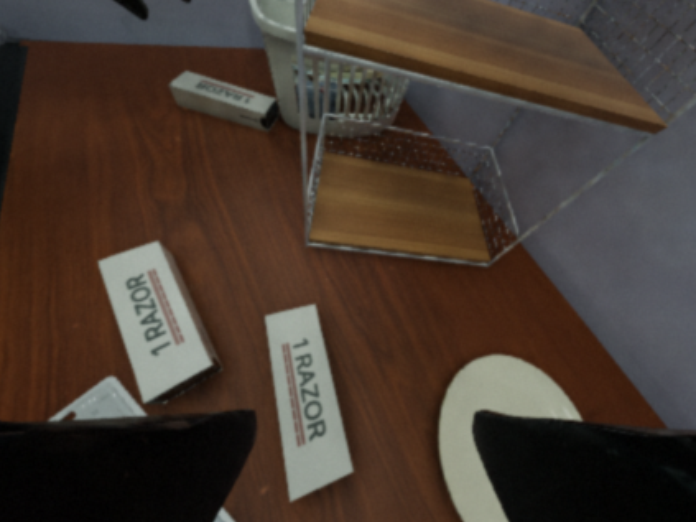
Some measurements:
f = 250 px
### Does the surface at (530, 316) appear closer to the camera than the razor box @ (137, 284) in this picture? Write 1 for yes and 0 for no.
0

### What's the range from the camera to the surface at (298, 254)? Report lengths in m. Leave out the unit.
0.367

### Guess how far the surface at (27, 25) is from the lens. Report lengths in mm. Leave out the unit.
545

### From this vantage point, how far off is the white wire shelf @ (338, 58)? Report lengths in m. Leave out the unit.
0.170

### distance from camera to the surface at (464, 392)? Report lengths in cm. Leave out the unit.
28.6

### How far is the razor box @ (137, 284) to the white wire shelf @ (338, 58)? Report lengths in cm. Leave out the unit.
29.4

